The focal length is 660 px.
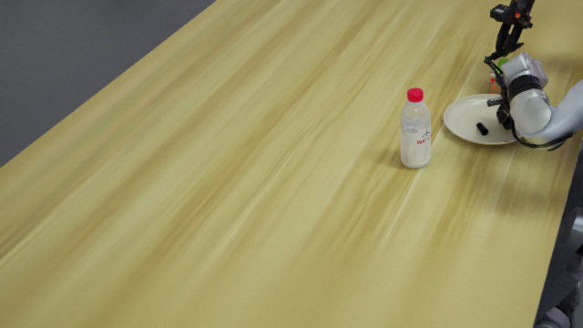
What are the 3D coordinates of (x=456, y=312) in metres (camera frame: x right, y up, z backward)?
(0.264, -0.237, -1.056)

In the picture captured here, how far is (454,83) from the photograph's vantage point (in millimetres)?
1610

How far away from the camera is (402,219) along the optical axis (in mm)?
1245

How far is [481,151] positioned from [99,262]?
800 mm

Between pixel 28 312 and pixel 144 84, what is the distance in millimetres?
791

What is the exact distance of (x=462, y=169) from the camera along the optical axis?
134.0 cm

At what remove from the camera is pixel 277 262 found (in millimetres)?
1191

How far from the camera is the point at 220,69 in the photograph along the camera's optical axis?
1.809 m

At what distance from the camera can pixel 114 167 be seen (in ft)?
4.902

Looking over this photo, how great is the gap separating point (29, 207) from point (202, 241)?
423 mm

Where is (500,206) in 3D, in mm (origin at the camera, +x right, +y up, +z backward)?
(393, -80, -1241)

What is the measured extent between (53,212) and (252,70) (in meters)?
0.663

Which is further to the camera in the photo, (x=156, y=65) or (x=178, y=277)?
(x=156, y=65)

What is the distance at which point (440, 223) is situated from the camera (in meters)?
1.223

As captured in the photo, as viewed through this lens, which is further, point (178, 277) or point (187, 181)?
point (187, 181)

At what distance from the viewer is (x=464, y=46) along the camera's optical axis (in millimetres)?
1754
